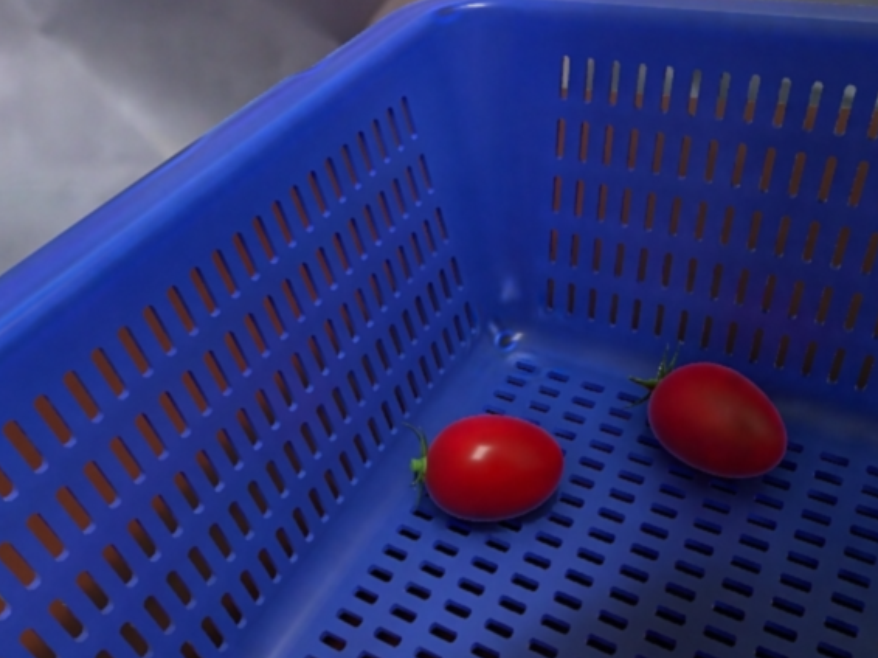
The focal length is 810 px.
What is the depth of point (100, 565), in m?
0.165
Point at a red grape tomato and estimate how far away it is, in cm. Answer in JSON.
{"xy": [497, 453], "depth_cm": 20.8}
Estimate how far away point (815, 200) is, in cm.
21.1
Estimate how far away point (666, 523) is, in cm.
21.8
